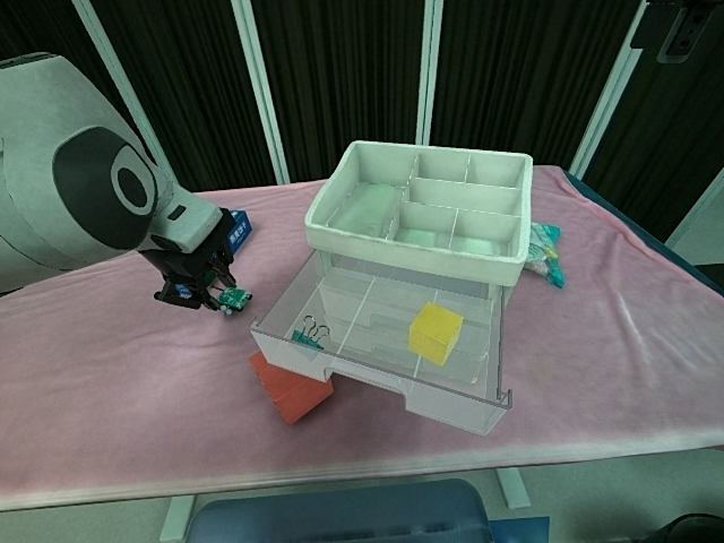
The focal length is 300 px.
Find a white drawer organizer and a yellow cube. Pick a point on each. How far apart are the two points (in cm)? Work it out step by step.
White drawer organizer: at (474, 204), depth ≈ 33.6 cm
Yellow cube: at (429, 332), depth ≈ 26.1 cm
Offset in the image plane ≈ 14.4 cm
Depth offset = 33.6 − 26.1 = 7.5 cm
Straight-line distance = √(offset in the image plane² + depth offset²) = √(14.4² + 7.5²) = 16.2 cm
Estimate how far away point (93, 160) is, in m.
0.22
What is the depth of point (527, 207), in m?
0.28
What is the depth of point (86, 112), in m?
0.25
